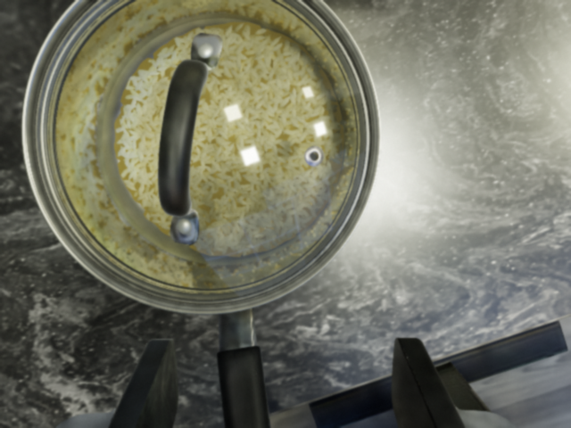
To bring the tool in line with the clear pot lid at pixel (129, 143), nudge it left.
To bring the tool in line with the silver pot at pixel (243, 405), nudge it left.
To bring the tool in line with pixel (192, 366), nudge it left.
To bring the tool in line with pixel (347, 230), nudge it right.
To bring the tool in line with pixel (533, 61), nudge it right.
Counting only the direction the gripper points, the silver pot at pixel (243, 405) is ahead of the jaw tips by 89 mm.
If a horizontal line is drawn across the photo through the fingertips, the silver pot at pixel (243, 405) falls below it.
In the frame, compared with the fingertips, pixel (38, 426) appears lower.
